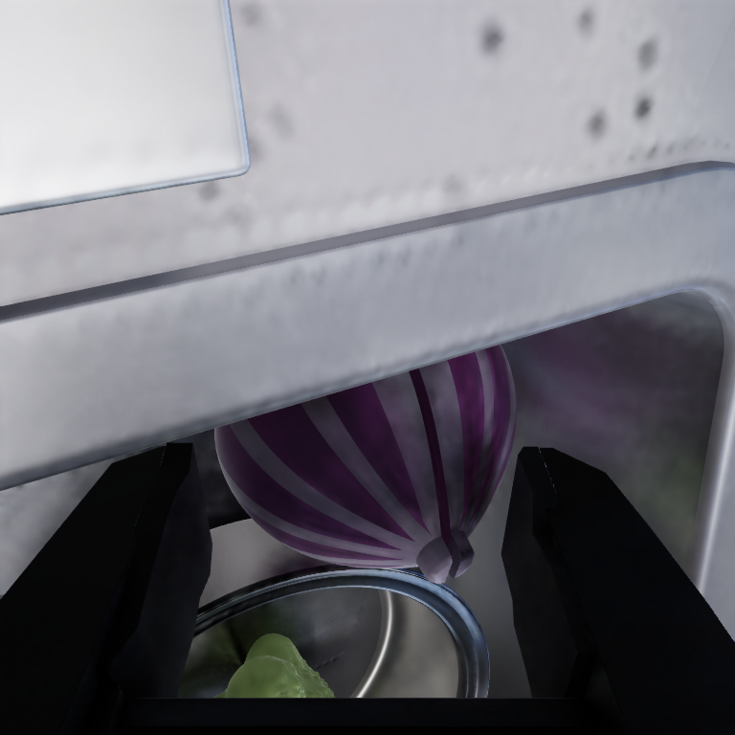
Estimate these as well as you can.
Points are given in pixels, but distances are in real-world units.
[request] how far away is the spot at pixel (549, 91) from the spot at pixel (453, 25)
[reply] 1.4cm
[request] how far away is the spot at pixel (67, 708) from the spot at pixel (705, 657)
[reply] 6.8cm
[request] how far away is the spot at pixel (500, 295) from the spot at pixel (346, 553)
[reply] 5.8cm
